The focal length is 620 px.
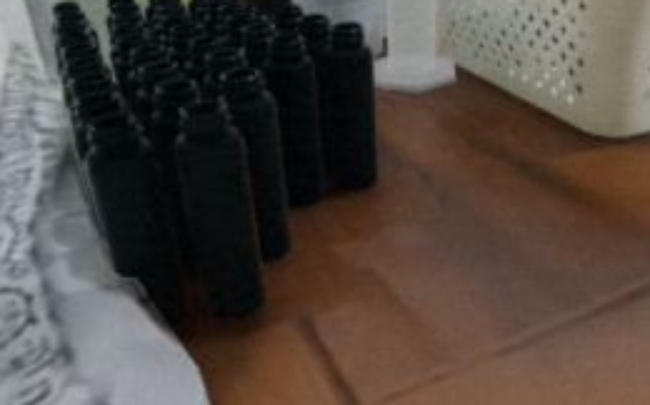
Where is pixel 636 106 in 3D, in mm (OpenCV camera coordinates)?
(132, -41, 263)

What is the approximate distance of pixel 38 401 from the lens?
13.5 centimetres

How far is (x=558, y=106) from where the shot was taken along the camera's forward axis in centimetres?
29.0

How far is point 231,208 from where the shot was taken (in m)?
0.168

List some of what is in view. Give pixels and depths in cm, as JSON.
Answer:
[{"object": "white perforated basket", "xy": [611, 83], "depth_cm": 25.8}, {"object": "small black bottle", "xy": [203, 126], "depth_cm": 15.8}]

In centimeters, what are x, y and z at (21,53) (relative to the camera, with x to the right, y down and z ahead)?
(-17.8, -8.8, 35.7)

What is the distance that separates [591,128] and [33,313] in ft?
0.761

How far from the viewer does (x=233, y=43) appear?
0.244 metres

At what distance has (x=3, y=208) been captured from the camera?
21.2cm

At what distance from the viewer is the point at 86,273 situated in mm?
177

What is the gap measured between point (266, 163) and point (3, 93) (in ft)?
0.611

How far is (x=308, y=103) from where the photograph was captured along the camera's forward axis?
21.9 cm

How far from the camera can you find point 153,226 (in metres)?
0.168

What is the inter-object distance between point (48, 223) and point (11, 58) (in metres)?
0.198
